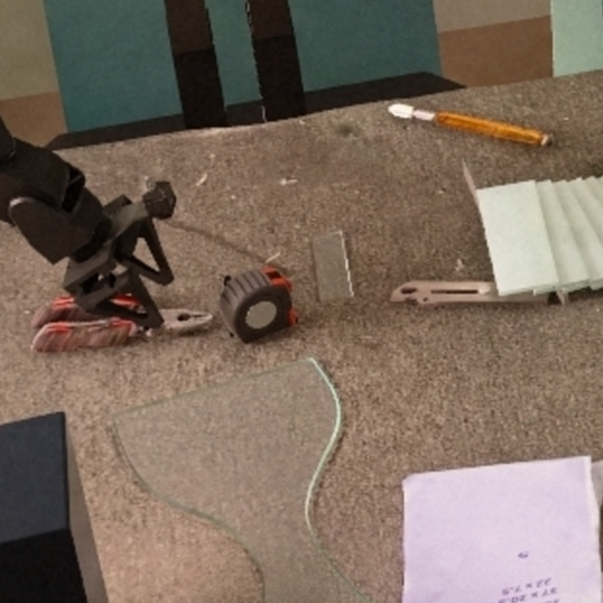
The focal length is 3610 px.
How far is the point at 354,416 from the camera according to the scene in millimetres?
3463

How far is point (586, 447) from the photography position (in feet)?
11.130

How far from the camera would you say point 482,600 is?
3246 mm

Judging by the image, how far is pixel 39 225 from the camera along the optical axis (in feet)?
11.368

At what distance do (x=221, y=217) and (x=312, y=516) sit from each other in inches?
17.92

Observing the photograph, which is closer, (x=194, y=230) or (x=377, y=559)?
(x=377, y=559)

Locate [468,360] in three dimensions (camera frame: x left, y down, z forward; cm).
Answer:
(-16.2, 5.7, 350.2)

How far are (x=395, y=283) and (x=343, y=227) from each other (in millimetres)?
107

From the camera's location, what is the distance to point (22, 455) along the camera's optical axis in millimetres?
3038

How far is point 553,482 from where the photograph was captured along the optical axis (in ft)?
10.981

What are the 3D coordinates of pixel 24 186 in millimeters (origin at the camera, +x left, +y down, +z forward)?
(265, -110, 3447)

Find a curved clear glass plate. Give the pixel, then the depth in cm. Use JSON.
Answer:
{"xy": [287, 433], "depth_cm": 344.9}

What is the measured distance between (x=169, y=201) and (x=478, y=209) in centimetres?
37.0

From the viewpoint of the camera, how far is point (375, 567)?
3.310 metres

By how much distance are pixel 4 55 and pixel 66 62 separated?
1.293 ft

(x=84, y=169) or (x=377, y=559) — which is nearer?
(x=377, y=559)

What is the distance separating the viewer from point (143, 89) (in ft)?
15.501
